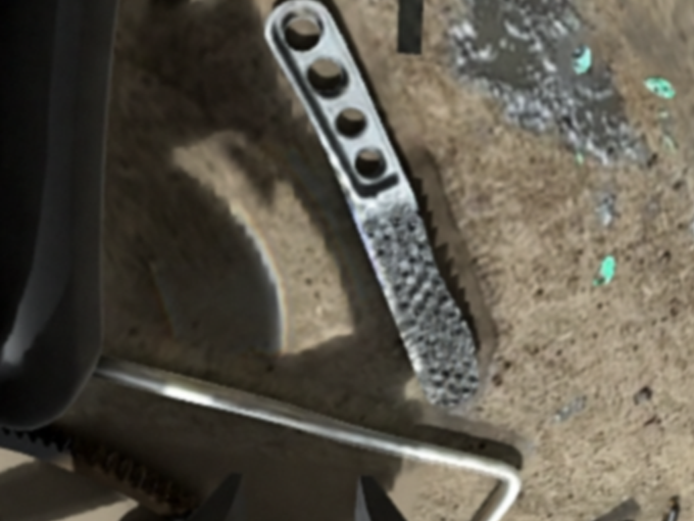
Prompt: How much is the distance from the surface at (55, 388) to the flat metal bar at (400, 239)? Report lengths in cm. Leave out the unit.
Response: 16.1

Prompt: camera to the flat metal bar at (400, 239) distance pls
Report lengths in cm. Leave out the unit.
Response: 24.7

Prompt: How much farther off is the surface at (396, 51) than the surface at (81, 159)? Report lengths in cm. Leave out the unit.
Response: 7.7

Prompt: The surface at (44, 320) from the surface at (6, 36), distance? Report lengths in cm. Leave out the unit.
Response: 8.4

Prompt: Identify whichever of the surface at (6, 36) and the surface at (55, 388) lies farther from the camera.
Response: surface at (55, 388)

